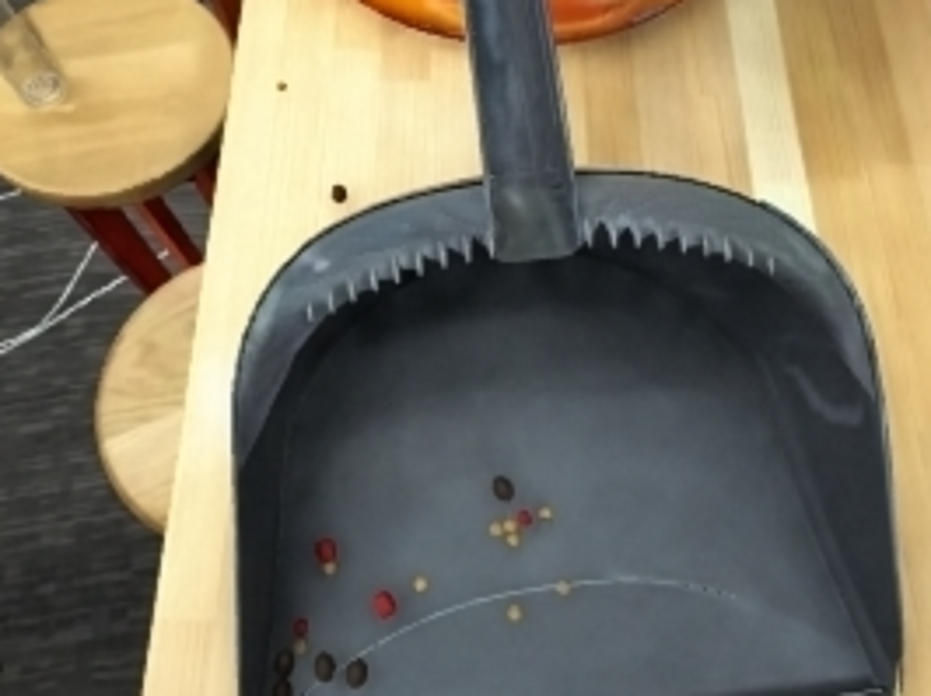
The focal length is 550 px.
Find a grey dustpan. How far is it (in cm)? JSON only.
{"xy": [747, 435], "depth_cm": 22.8}
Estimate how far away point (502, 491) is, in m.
0.212
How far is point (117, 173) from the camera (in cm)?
64.4
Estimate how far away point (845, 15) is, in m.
0.289
